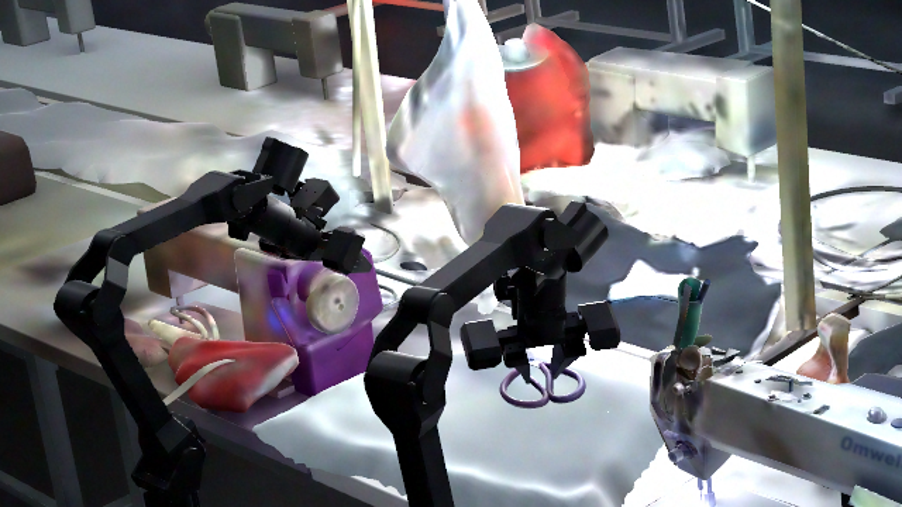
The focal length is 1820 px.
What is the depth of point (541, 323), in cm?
213.8
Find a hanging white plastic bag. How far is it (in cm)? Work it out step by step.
Location: (434, 127)
Opposite edges: (386, 138), (512, 112)
Size in the image = sqrt((512 - 386)^2 + (138 - 112)^2) = 129 px
Real size: about 21.1 cm
Depth = focal length * real size / size in the image = 1820 * 21.1 / 129 = 297.7 cm
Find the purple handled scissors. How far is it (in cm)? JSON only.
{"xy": [560, 399], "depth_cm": 219.4}
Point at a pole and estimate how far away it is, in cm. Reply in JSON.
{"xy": [784, 16], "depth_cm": 269.0}
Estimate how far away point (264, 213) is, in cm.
246.4
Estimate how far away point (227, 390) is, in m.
2.780
